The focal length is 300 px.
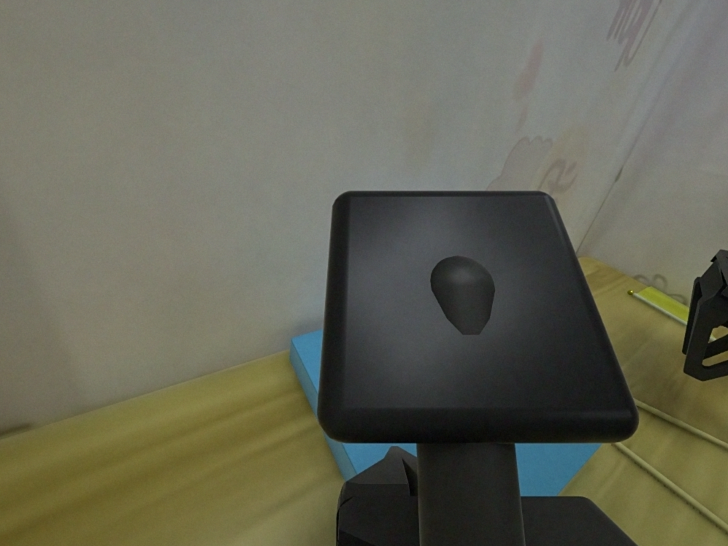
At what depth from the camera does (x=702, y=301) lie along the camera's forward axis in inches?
9.67

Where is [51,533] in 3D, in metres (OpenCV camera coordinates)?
(-0.166, 0.139, 0.158)

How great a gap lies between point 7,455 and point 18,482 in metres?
0.02

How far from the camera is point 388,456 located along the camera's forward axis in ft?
0.41

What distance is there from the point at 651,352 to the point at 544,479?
34.0 cm

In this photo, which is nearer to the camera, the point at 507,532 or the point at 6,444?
the point at 507,532

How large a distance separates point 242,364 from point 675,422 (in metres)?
0.44

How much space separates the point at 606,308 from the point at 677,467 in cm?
27.3

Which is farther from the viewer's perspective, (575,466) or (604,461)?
(604,461)

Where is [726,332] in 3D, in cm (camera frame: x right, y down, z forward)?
(62.4, 10.3, 50.1)

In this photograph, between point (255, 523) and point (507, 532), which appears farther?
point (255, 523)

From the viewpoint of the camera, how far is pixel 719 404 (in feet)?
1.14

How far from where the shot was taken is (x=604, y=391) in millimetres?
37

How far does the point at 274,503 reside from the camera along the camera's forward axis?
187mm

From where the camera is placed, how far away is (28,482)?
173mm

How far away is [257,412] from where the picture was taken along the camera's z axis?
23.1cm

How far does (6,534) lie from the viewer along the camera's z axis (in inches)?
6.09
